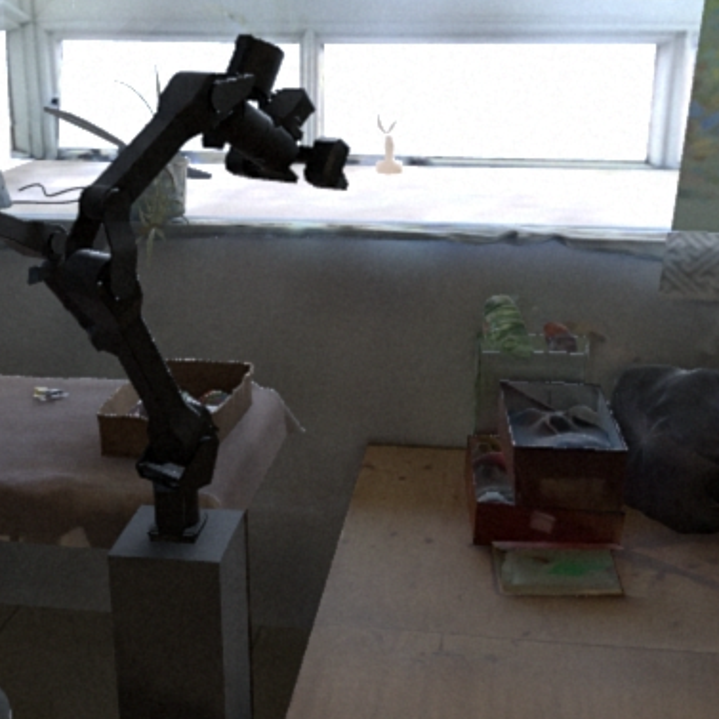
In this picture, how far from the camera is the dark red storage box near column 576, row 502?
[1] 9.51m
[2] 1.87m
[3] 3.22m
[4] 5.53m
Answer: [2]
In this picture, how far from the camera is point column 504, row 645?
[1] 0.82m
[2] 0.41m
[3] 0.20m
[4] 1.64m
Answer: [4]
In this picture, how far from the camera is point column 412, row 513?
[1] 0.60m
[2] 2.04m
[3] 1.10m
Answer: [2]
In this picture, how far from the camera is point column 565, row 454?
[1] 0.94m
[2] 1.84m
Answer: [2]
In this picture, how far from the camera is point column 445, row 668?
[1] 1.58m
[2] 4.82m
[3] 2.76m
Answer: [1]
